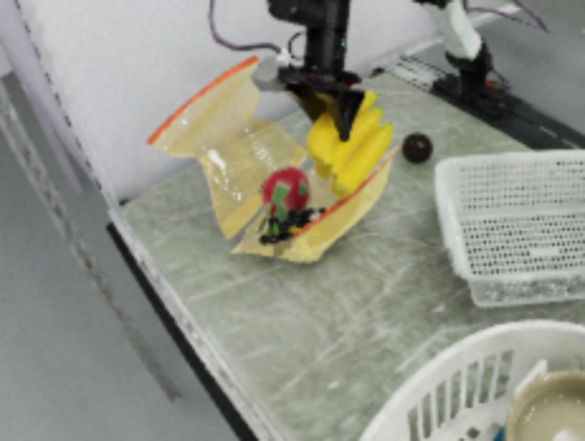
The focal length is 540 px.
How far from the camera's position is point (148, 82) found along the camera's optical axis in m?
1.029

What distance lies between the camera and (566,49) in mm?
1289

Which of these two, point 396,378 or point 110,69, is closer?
point 396,378

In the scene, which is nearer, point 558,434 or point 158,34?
point 558,434

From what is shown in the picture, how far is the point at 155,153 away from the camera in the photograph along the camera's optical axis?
112.0 centimetres

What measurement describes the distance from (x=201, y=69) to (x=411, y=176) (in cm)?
47.3

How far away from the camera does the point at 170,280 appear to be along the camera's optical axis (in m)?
0.913

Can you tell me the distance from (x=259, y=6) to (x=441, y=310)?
717mm

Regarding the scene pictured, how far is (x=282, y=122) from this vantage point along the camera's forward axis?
121.5 centimetres

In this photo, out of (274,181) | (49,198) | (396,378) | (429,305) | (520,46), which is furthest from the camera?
(520,46)

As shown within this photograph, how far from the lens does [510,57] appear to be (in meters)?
1.286

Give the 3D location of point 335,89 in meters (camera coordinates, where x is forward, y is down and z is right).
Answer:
(0.694, -0.170, 0.055)

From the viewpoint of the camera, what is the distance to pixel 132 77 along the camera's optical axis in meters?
1.007

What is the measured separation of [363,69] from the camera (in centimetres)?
132.5

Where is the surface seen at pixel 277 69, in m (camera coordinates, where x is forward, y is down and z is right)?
(0.651, -0.185, -0.019)

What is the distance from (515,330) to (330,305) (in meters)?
0.329

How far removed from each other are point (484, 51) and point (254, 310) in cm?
70.5
